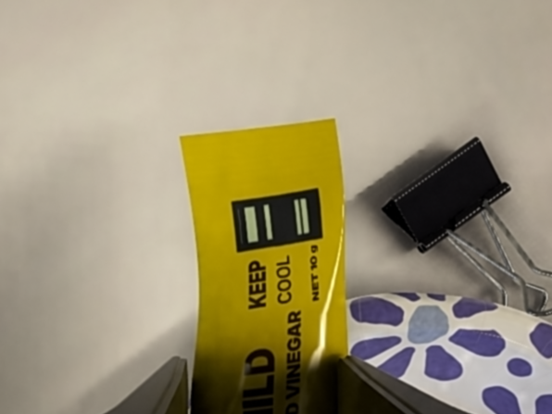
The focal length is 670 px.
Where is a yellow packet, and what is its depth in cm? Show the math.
Position in the image: (264, 206)
Opposite edges: (193, 368), (336, 364)
Span in pixels = √((336 - 193)² + (368 - 364)²) = 143 px
Real span ≈ 2.6 cm
Distance from the camera = focal length · real span / span in pixels = 670 · 2.6 / 143 = 12.2 cm
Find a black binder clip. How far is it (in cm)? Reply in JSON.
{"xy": [437, 197], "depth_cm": 19.8}
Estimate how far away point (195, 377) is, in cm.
12.0
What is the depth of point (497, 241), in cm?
20.2
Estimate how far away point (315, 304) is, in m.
0.119
